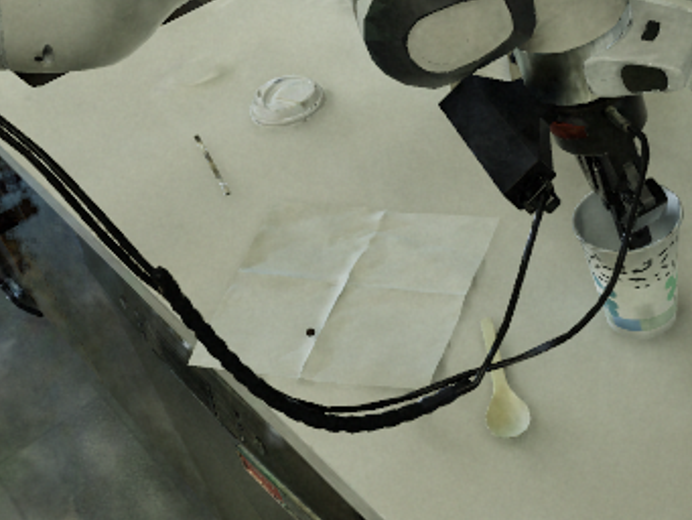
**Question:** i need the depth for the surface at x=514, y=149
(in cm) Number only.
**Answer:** 71.2

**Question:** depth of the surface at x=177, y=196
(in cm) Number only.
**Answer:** 122.3

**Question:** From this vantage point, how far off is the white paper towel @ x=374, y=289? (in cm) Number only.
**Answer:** 101.7

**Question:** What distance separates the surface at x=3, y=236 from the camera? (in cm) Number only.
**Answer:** 216.0

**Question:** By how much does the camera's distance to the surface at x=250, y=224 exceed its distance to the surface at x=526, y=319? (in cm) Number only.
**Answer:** 20.4

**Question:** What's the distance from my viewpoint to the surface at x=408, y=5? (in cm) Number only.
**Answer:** 64.7

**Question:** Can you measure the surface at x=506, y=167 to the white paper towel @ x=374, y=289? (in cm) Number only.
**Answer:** 33.1

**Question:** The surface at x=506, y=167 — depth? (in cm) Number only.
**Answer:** 70.9

